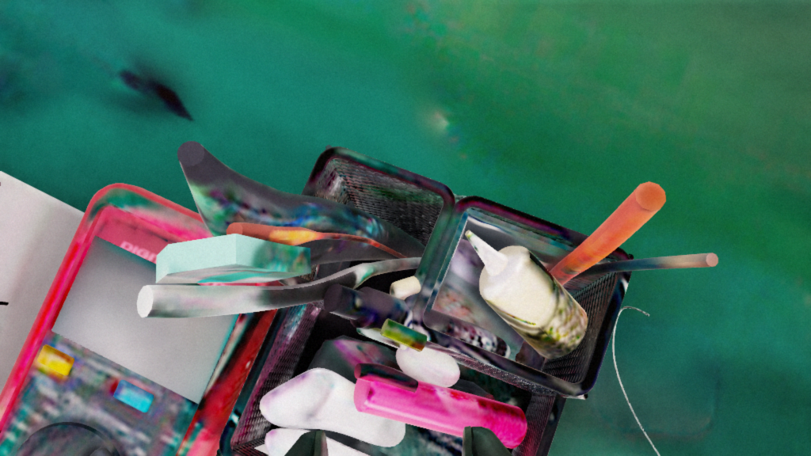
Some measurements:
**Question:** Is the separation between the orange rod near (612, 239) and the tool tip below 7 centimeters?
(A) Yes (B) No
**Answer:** (B) No

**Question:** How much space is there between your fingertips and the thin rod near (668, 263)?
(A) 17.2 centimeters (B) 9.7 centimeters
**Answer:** (B) 9.7 centimeters

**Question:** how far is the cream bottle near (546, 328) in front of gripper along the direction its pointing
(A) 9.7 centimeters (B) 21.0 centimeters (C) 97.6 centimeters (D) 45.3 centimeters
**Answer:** (A) 9.7 centimeters

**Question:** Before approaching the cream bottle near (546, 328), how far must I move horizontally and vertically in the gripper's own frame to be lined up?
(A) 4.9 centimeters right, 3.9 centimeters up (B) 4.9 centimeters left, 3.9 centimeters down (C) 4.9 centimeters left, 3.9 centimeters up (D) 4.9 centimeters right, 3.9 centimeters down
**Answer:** (D) 4.9 centimeters right, 3.9 centimeters down

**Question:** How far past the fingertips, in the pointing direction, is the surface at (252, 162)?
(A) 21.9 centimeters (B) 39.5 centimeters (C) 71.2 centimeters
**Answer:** (A) 21.9 centimeters

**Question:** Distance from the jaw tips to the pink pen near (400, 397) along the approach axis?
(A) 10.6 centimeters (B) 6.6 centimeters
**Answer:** (A) 10.6 centimeters

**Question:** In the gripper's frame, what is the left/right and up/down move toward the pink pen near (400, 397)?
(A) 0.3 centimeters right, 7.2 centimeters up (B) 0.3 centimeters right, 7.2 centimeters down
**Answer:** (B) 0.3 centimeters right, 7.2 centimeters down

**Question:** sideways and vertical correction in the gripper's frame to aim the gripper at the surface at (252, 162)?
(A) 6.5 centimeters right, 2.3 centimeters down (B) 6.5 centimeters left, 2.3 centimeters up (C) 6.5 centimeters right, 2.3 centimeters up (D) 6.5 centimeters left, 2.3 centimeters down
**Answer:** (D) 6.5 centimeters left, 2.3 centimeters down

